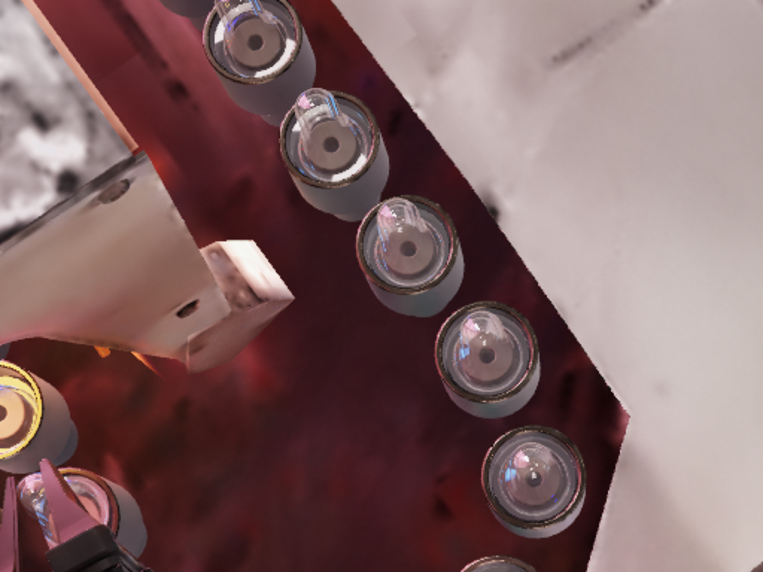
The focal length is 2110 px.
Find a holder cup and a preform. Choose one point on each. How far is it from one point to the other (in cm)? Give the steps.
Holder cup: pixel (452, 273), depth ≈ 80.5 cm
Preform: pixel (519, 468), depth ≈ 73.9 cm
Difference in the image plane ≈ 7.2 cm
Depth difference = 80.5 - 73.9 = 6.6 cm
Distance = √(difference in the image plane² + depth difference²) = √(7.2² + 6.6²) = 9.8 cm
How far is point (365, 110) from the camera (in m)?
0.809
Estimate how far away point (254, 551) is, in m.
0.879
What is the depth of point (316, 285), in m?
0.899
